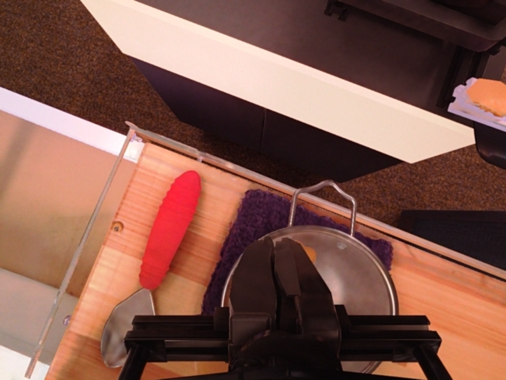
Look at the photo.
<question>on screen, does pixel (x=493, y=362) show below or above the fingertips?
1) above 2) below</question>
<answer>2) below</answer>
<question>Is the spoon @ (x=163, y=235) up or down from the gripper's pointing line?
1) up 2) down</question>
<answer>2) down</answer>
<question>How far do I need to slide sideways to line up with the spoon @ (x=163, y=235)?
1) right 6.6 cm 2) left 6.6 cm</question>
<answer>2) left 6.6 cm</answer>
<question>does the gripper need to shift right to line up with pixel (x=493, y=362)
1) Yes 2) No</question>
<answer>1) Yes</answer>
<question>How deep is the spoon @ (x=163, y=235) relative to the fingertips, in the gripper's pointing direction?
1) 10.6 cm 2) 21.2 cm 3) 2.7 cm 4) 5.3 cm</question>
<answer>4) 5.3 cm</answer>
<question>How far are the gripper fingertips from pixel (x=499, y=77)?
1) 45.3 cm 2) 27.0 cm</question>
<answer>2) 27.0 cm</answer>
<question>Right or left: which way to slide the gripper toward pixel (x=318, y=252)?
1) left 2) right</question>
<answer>2) right</answer>
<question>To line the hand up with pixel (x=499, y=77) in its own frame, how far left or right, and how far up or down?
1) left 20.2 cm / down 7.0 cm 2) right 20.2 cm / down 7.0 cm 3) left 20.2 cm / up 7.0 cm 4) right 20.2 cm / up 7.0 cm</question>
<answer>4) right 20.2 cm / up 7.0 cm</answer>
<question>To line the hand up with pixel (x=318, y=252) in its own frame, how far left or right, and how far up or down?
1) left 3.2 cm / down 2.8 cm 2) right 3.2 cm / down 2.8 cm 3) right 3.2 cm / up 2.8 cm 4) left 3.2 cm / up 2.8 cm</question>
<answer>2) right 3.2 cm / down 2.8 cm</answer>
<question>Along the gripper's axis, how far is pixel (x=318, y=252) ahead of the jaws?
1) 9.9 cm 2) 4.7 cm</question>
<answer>2) 4.7 cm</answer>
